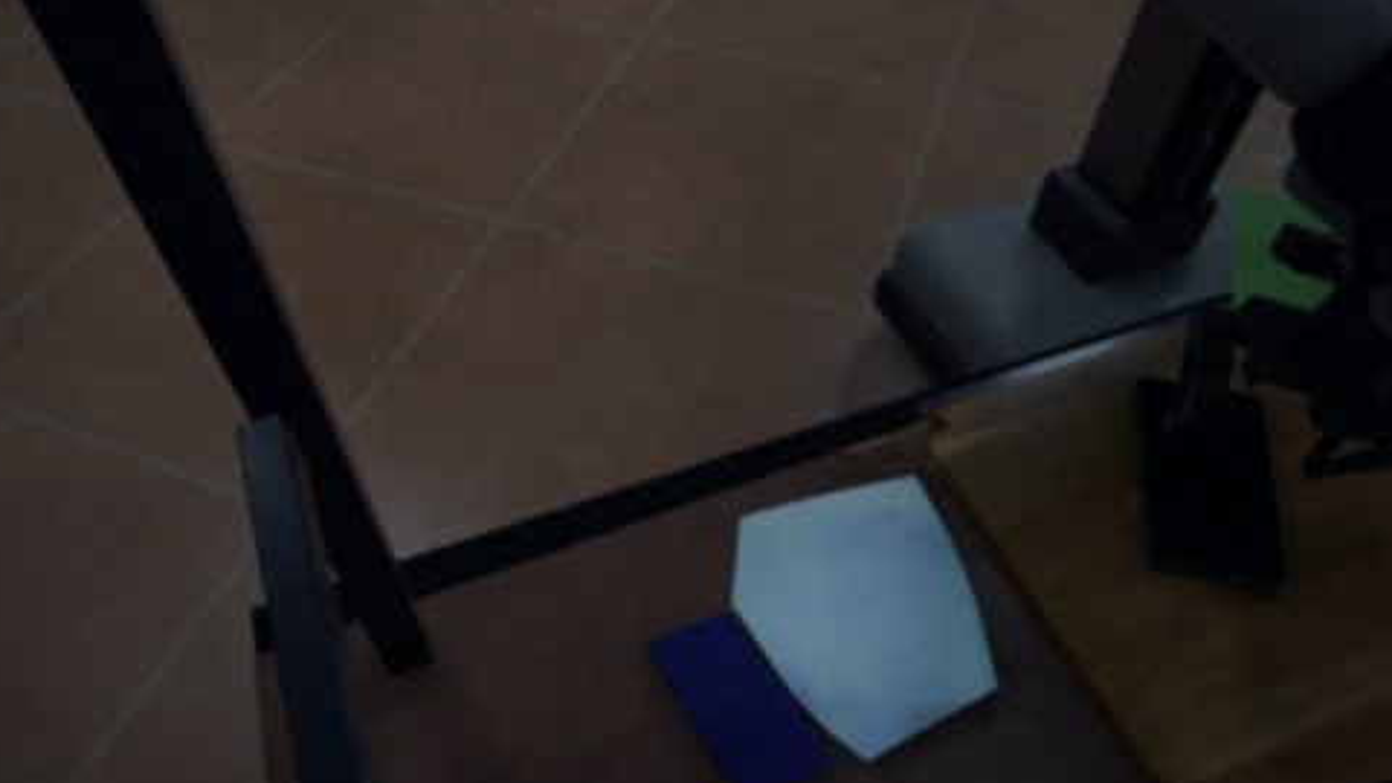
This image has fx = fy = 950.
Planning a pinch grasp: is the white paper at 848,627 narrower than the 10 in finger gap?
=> Yes.
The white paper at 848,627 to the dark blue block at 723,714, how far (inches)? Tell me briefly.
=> approx 3.9 in
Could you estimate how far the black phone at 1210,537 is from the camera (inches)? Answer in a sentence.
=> I'd estimate 24.0 in.
